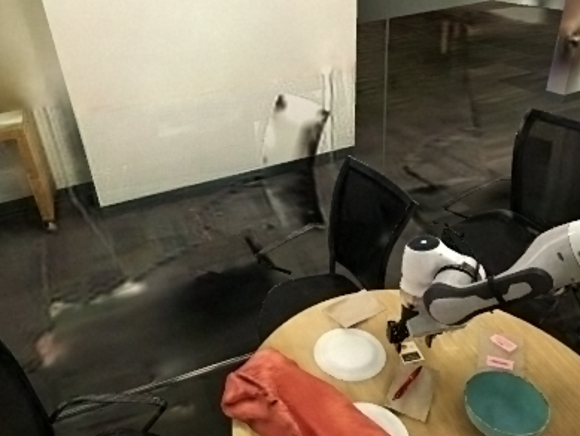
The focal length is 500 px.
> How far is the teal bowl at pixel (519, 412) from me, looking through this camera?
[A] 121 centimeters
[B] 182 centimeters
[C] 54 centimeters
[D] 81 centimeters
A
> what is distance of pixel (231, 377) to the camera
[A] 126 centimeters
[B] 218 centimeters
A
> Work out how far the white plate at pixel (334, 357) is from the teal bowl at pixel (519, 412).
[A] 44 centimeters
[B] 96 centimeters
A
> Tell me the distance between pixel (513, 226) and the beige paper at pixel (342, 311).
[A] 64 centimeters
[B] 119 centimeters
B
